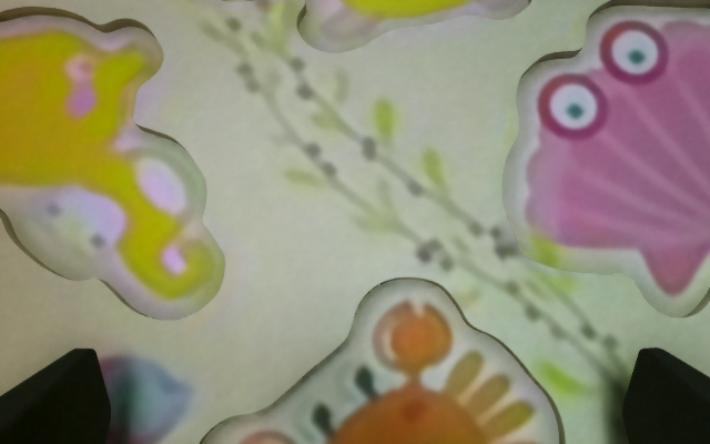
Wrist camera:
The distance from the camera to point x=254, y=391 is 11.5 cm.
In the real scene, point x=572, y=26 and point x=256, y=63 are separated by 6.1 cm, point to point.
Point x=68, y=183 appears at a camera distance of 12.6 cm.
In camera coordinates, point x=572, y=26 has a depth of 12.9 cm.
Seen from the camera, point x=416, y=90 lies at a depth of 12.6 cm.
